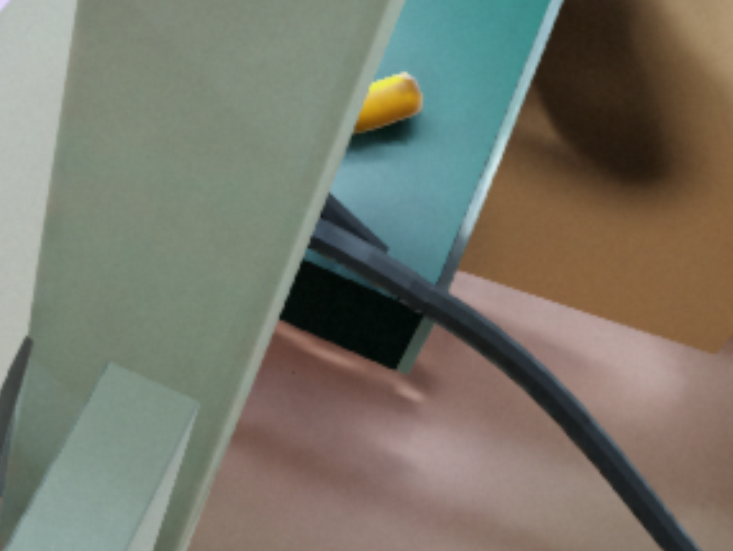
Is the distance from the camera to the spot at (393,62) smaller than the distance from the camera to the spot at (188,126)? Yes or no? no
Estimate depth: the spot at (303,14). Its depth is about 221 mm.
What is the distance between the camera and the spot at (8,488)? Around 375 mm.
